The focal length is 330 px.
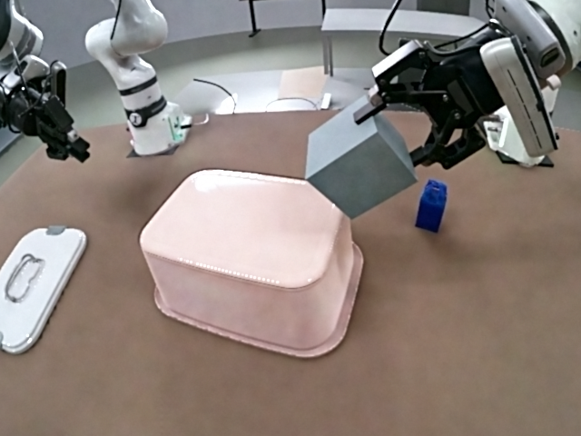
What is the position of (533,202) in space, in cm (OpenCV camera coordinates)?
(54.3, -3.4, 60.8)

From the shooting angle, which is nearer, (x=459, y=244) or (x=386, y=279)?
(x=386, y=279)

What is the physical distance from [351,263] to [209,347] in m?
0.257

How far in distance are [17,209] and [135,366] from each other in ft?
2.432

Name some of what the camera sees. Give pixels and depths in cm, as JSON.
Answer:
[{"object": "pink bin", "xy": [251, 290], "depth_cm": 38.2}, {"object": "white lid", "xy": [33, 295], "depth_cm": 52.0}, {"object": "grey block", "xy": [338, 157], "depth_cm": 31.9}]

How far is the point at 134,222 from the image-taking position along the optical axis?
2.237ft

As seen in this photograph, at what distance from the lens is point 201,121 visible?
1.024 metres

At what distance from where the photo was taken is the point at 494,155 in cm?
74.8

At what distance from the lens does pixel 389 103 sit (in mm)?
304

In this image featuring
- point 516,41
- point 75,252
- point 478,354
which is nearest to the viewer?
point 516,41

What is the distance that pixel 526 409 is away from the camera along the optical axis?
0.320m

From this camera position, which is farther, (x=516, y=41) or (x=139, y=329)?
(x=139, y=329)

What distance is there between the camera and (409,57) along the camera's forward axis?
0.876 ft

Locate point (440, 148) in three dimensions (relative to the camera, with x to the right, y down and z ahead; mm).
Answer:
(164, -76, 333)

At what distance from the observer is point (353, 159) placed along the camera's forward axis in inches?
12.55

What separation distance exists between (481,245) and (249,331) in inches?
17.05

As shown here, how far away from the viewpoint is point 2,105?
399mm

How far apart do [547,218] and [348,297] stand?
48.4cm
